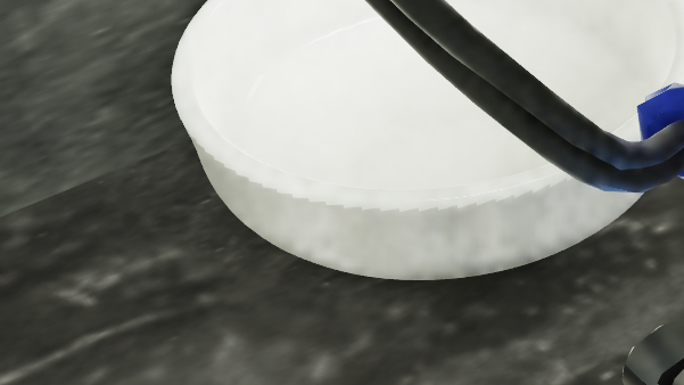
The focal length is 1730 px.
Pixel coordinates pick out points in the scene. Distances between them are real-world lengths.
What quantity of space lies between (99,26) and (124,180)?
4.8cm

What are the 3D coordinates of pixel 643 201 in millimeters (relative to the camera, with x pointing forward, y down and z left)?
(472, 2, -83)

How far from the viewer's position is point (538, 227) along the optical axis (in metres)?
0.412

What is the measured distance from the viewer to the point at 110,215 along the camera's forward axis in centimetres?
49.4

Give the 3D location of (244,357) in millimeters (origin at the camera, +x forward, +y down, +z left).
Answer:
(441, 42, 25)

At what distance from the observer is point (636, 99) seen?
0.471 m

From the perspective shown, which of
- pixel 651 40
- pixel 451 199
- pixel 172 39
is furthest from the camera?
pixel 172 39

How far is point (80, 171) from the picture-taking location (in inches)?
19.90

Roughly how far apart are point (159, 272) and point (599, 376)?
0.126m

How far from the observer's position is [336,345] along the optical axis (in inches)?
17.32

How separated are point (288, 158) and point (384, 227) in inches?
3.05

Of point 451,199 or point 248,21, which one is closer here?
point 451,199

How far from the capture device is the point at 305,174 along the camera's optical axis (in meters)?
0.476

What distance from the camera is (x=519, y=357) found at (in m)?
0.429

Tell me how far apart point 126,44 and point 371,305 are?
0.351 feet

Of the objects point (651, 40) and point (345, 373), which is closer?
point (345, 373)

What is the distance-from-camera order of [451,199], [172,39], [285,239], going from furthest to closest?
[172,39] > [285,239] > [451,199]

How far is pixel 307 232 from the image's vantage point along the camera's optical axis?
420 millimetres

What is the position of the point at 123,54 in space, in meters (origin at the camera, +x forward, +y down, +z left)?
(0.493, -0.039, 0.062)

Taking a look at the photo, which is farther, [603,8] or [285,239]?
[603,8]

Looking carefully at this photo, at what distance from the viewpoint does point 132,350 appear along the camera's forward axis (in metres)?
0.448

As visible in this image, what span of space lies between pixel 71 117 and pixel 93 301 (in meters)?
0.059

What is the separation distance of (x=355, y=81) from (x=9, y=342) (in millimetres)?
126
